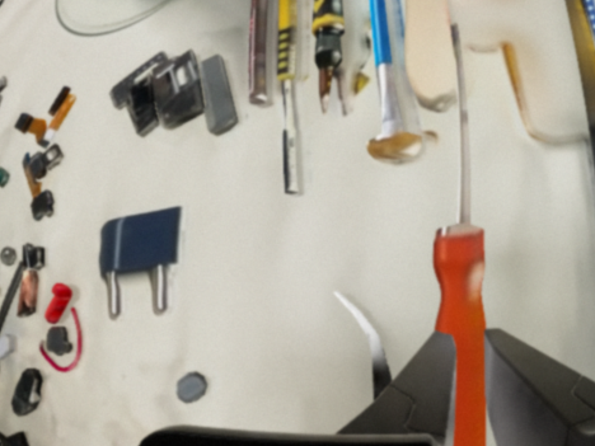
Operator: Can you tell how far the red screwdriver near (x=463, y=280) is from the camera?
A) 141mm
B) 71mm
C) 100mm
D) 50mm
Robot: C
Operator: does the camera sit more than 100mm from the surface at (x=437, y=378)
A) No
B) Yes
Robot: A
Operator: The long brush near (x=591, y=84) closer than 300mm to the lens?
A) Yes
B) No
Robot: A
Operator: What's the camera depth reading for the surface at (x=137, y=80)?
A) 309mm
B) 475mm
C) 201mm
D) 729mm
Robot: C
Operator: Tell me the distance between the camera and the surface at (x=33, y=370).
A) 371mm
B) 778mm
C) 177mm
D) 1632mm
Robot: C
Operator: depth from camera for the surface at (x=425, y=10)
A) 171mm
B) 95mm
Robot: A
